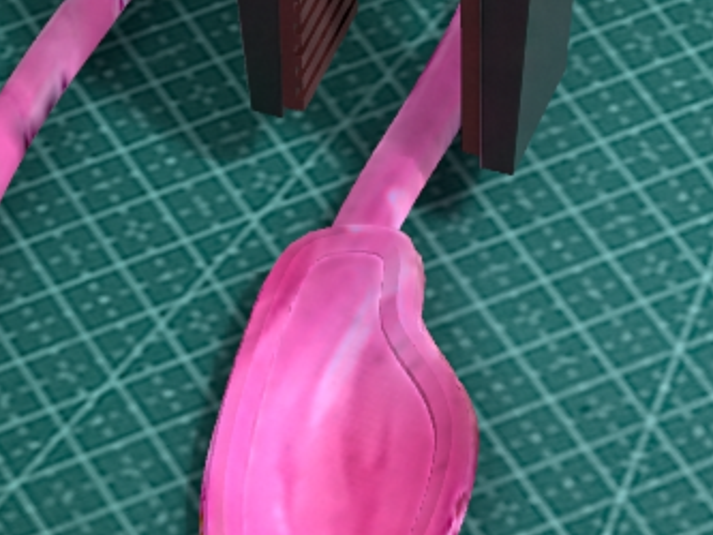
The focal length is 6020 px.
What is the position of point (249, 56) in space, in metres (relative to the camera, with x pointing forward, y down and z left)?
(0.817, -0.029, 0.015)

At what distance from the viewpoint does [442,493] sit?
785 mm

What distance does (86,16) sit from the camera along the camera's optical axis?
850mm

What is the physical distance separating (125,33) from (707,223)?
91 mm

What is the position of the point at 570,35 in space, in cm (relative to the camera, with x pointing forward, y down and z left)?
(85.9, -3.3, -3.1)

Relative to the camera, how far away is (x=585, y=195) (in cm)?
83.6

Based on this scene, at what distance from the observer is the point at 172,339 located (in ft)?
2.686

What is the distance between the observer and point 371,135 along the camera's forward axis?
0.845 metres

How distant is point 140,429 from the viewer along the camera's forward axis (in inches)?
31.78

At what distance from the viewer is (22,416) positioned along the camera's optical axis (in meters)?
0.809

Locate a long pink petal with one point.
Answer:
(332, 411)

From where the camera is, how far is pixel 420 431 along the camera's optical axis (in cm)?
79.4
